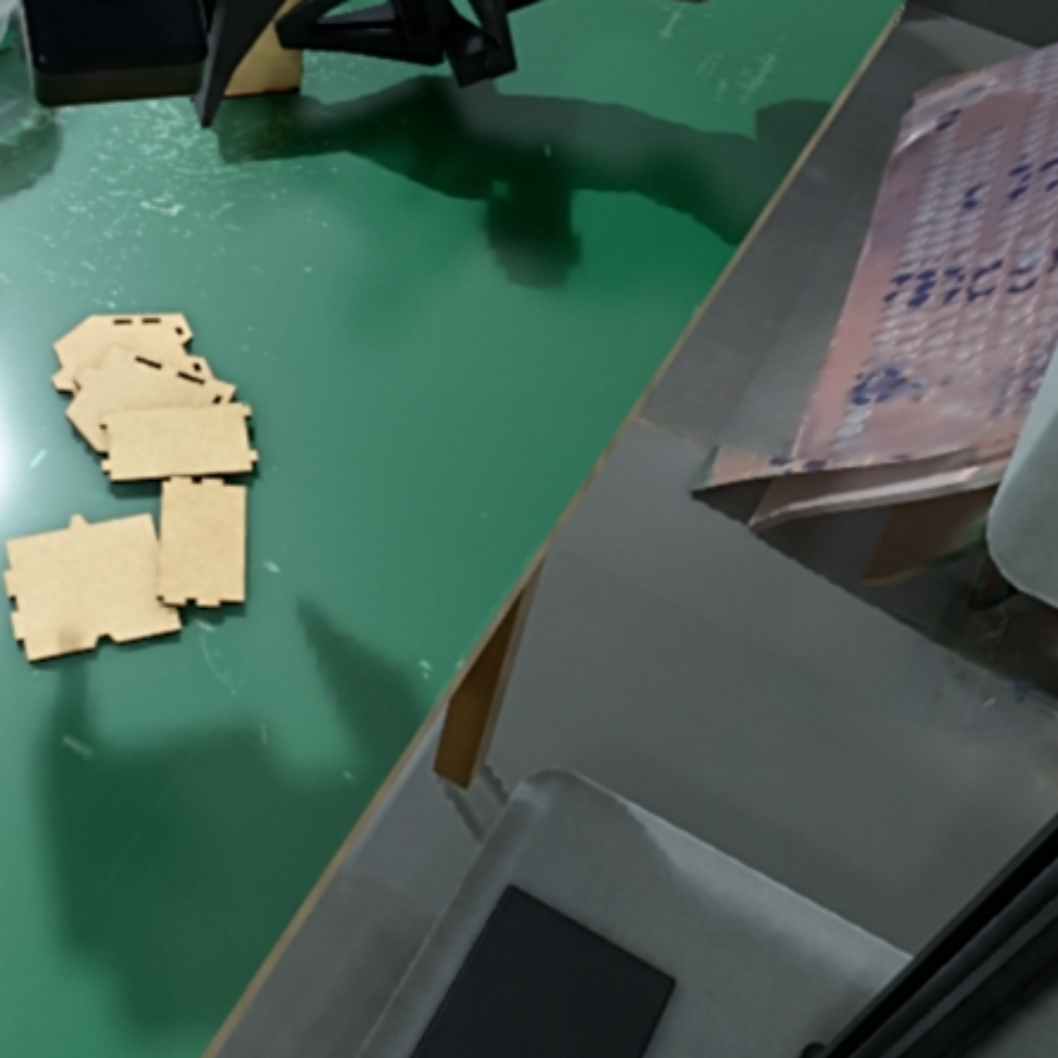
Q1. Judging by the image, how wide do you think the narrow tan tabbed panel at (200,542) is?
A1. 1.2 in

